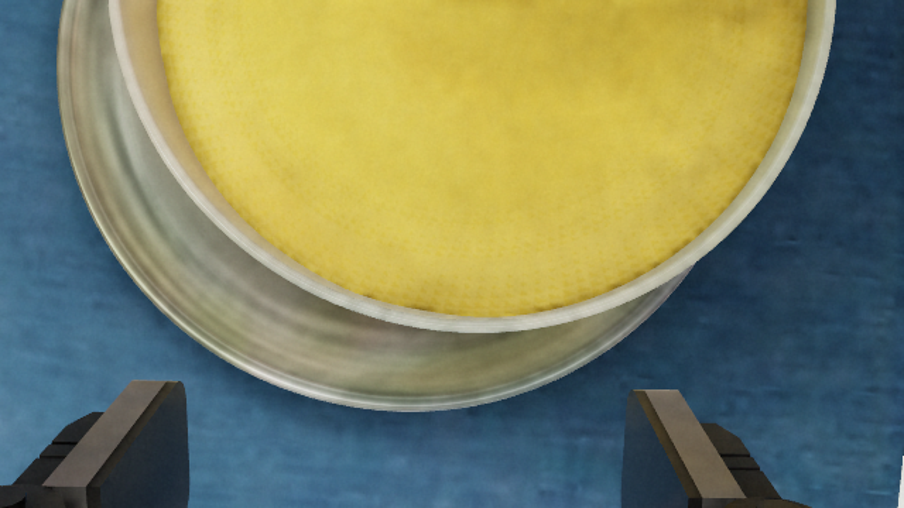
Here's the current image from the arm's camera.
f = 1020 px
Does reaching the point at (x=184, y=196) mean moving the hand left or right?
Left, that's it.

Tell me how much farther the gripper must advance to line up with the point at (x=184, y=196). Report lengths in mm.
The point at (x=184, y=196): 72 millimetres.

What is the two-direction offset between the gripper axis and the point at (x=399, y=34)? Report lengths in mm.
Move the gripper 2 millimetres to the left and 59 millimetres up.

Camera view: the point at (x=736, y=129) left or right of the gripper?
That's right.

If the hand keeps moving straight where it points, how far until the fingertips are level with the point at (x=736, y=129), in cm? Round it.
3 centimetres ahead.

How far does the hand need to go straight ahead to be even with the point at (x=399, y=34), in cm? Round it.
4 centimetres more.

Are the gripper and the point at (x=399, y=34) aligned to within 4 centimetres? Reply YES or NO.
NO

